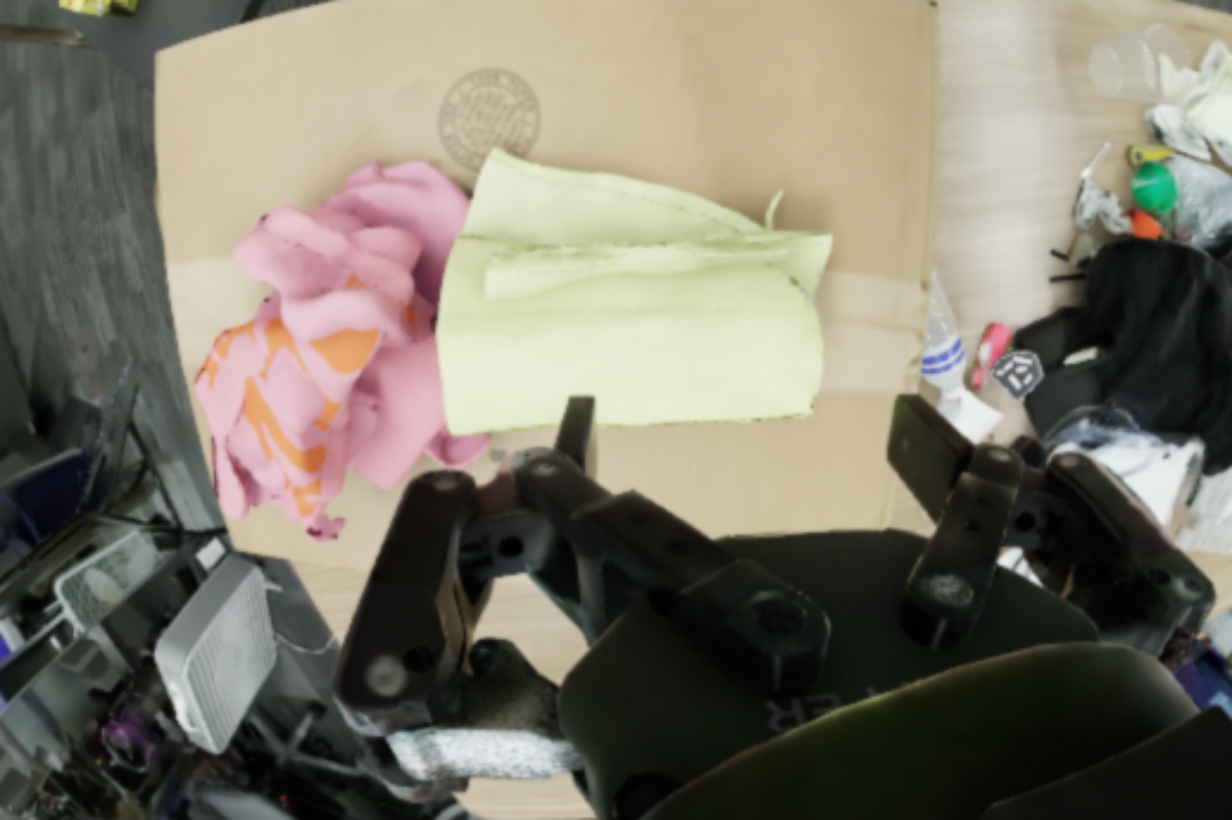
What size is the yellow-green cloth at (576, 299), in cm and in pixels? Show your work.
Physical span ≈ 15.5 cm
Edge pixels: (442, 289), (817, 317)
Span in the image = sqrt((817 - 442)^2 + (317 - 289)^2) = 376 px
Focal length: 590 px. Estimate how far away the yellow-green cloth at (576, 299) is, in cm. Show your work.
Depth = focal length * physical span / span in the image = 590 * 15.5 / 376 = 24.3 cm
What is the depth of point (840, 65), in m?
0.261
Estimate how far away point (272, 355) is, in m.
0.221
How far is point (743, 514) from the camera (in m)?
0.340
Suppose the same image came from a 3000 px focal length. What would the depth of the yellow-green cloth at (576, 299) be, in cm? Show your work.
Depth = focal length * physical span / span in the image = 3000 * 15.5 / 376 = 123.7 cm
